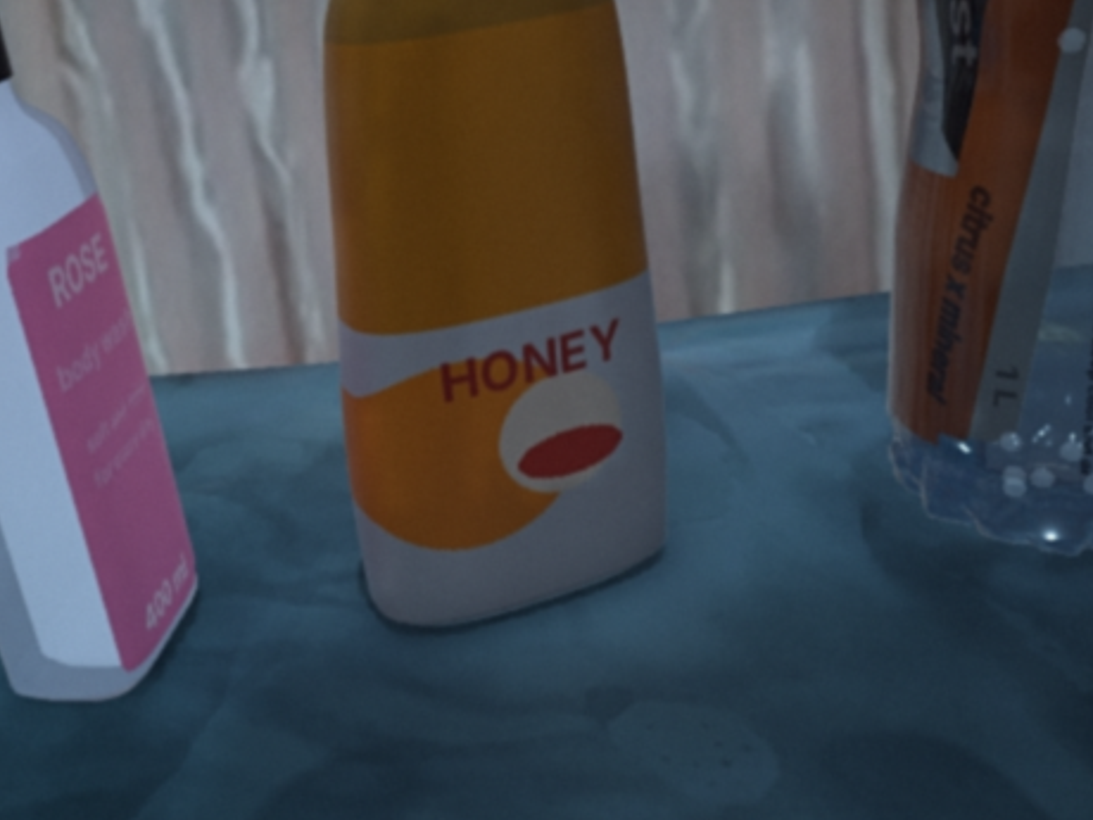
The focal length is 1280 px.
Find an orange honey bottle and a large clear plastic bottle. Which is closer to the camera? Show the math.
Orange honey bottle: pixel (554, 298), depth ≈ 33.9 cm
Large clear plastic bottle: pixel (1084, 136), depth ≈ 27.8 cm
Comparison: 27.8 < 33.9
Answer: large clear plastic bottle
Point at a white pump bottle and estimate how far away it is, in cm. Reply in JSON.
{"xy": [51, 331], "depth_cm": 31.7}
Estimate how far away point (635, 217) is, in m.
0.346
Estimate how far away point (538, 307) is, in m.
0.338
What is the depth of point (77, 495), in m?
0.329
